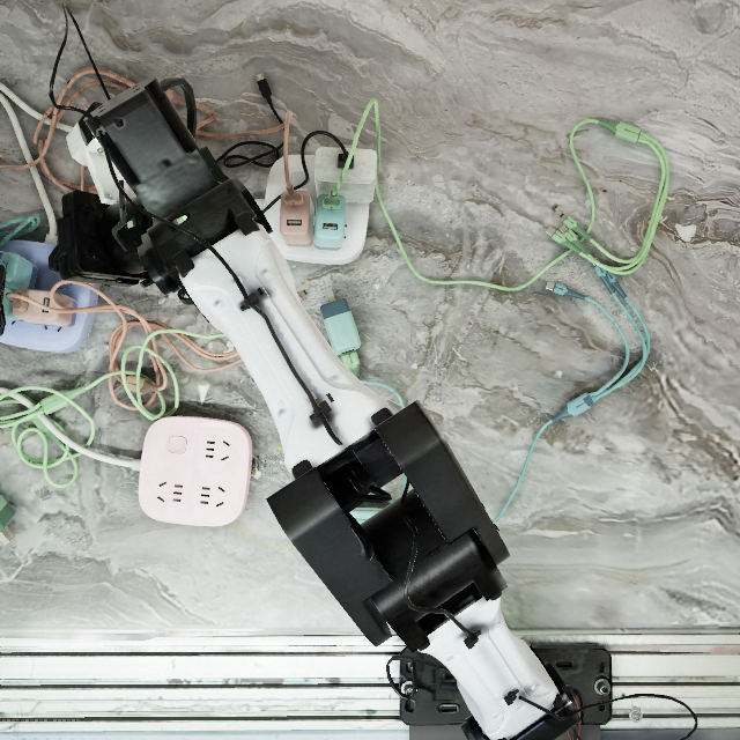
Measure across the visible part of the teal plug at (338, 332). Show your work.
Actual size ≈ 2.7 cm
Opposite edges: (328, 336), (355, 327)
Apparent size = √((355 − 328)² + (336 − 327)²) = 28 px
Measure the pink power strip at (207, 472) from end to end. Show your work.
Actual size ≈ 11.1 cm
Opposite edges: (131, 465), (250, 476)
Apparent size = √((250 − 131)² + (476 − 465)²) = 120 px
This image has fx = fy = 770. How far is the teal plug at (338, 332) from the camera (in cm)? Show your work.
Distance = focal length × actual size ÷ apparent size = 770 × 2.7 ÷ 28 = 74.2 cm
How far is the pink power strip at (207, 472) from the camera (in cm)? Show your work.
Distance = focal length × actual size ÷ apparent size = 770 × 11.1 ÷ 120 = 71.2 cm
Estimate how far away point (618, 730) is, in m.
0.74
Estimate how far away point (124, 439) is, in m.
0.73
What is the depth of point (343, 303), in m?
0.71
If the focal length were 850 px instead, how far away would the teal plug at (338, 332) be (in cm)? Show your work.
Distance = focal length × actual size ÷ apparent size = 850 × 2.7 ÷ 28 = 82.0 cm
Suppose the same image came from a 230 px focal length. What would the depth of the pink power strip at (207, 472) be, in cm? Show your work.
Distance = focal length × actual size ÷ apparent size = 230 × 11.1 ÷ 120 = 21.3 cm
